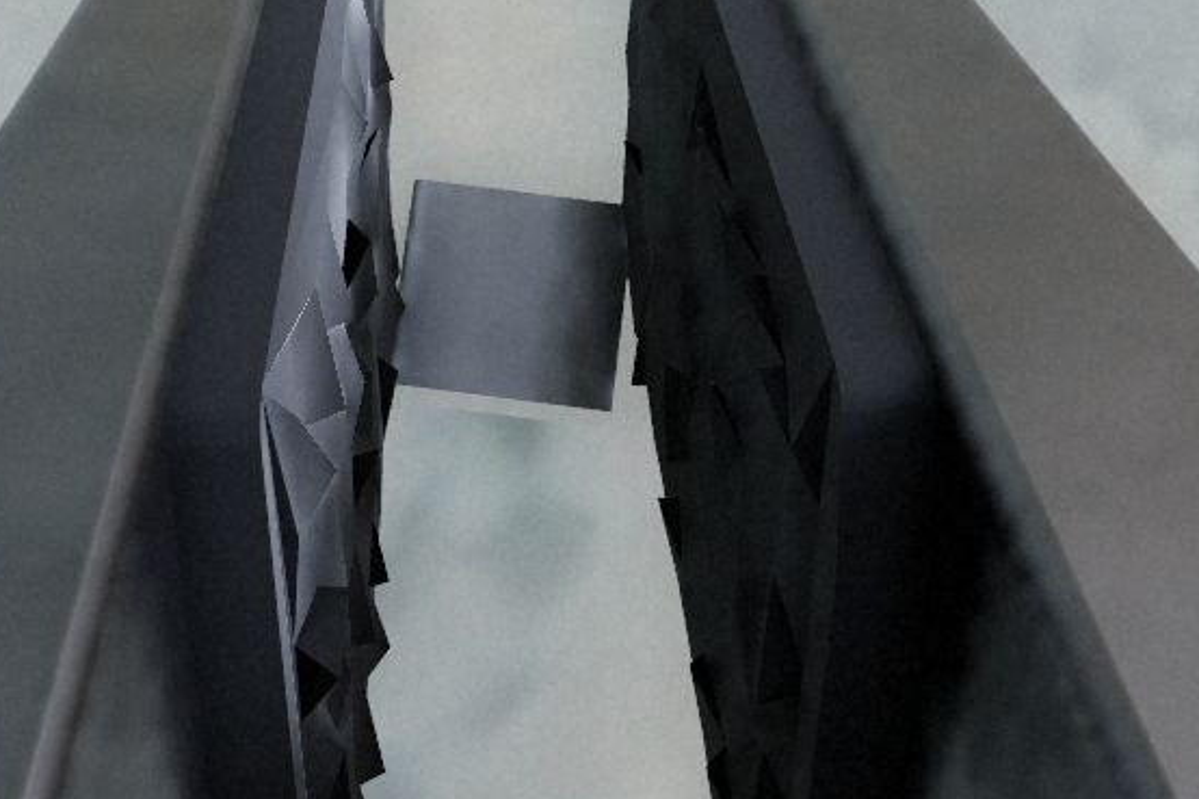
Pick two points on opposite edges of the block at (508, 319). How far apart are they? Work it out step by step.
True span ≈ 1.0 cm
Opposite edges: (497, 413), (524, 193)
Span in pixels = √((524 - 497)² + (413 - 193)²) = 222 px
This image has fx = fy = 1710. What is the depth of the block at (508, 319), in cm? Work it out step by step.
Distance from the camera = focal length · true span / span in pixels = 1710 · 1.0 / 222 = 7.7 cm
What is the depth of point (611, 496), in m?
0.11
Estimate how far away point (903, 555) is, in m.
0.04
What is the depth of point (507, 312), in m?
0.08
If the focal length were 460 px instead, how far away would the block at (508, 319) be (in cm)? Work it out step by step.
Distance from the camera = focal length · true span / span in pixels = 460 · 1.0 / 222 = 2.1 cm
